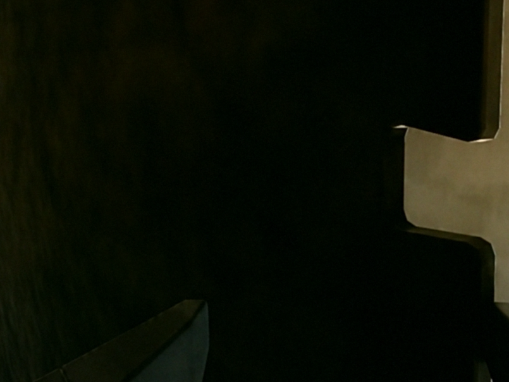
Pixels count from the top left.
* **gripper centering move for point (496, 63):** right by 2.7 centimeters, up by 5.1 centimeters
* **point (129, 294) from gripper fingertips:** 11.2 centimeters
* **point (496, 63) distance from viewpoint:** 9.8 centimeters
